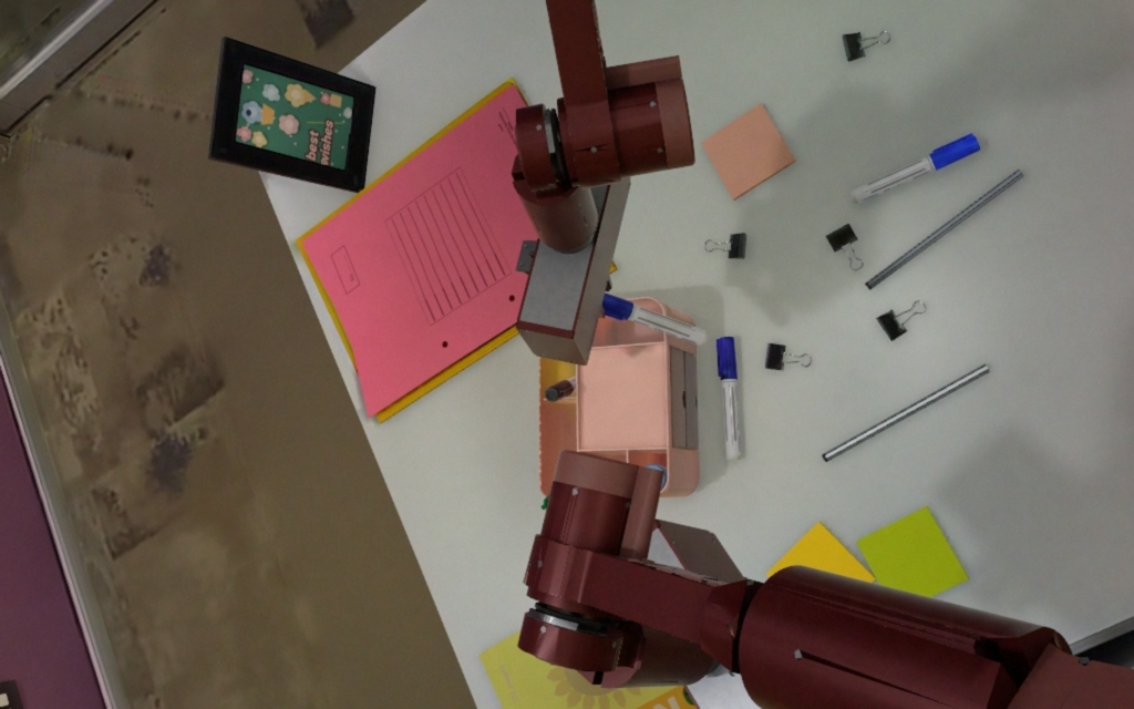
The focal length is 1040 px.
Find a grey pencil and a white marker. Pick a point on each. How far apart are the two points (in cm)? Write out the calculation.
Grey pencil: at (946, 226), depth ≈ 99.9 cm
White marker: at (729, 399), depth ≈ 105.6 cm
Difference in the image plane ≈ 26.2 cm
Depth difference = 105.6 − 99.9 = 5.7 cm
Total distance = √(difference in the image plane² + depth difference²) = √(26.2² + 5.7²) = 26.8 cm
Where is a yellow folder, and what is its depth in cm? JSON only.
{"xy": [494, 93], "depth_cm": 122.5}
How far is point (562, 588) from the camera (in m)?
0.497
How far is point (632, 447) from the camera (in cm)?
101.8
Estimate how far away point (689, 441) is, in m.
1.051
